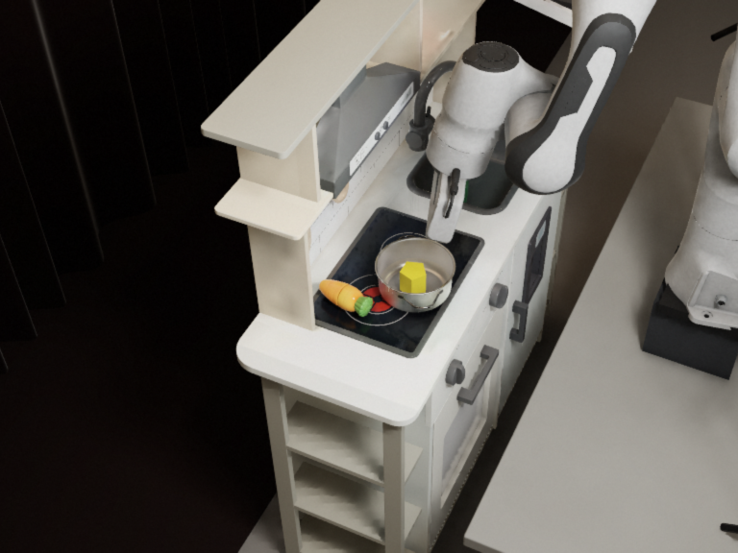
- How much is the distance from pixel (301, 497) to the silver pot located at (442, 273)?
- approx. 0.46 meters
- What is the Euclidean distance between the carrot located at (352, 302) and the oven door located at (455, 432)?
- approx. 0.38 meters
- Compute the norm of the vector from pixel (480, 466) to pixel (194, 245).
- approx. 0.88 meters
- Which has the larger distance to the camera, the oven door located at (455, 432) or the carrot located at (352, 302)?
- the oven door
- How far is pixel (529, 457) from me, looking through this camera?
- approx. 1.60 meters
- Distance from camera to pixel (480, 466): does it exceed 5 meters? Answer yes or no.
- no
